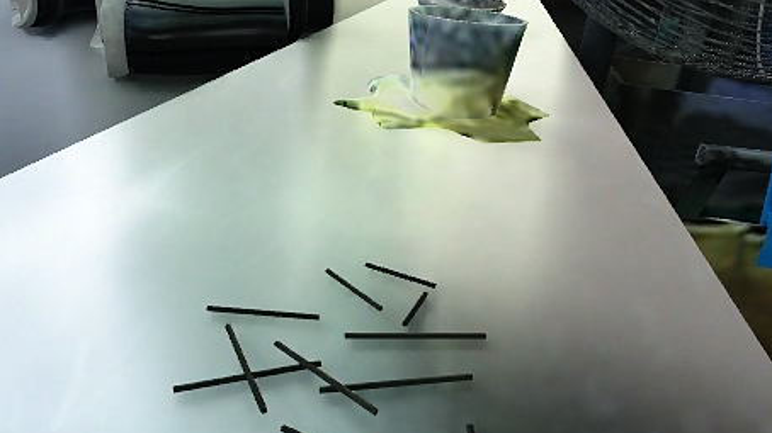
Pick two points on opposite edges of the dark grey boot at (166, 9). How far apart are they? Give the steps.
Physical size ≈ 14.1 cm
Endpoints: (96, 12), (283, 5)
Apparent size = √((283 - 96)² + (12 - 5)²) = 187 px
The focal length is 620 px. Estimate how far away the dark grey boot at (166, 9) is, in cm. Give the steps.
Distance = focal length × physical size / apparent size = 620 × 14.1 / 187 = 46.7 cm
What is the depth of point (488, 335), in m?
0.143
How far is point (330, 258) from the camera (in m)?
0.170
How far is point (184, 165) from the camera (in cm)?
22.6
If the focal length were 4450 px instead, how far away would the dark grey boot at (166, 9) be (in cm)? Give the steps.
Distance = focal length × physical size / apparent size = 4450 × 14.1 / 187 = 335.5 cm
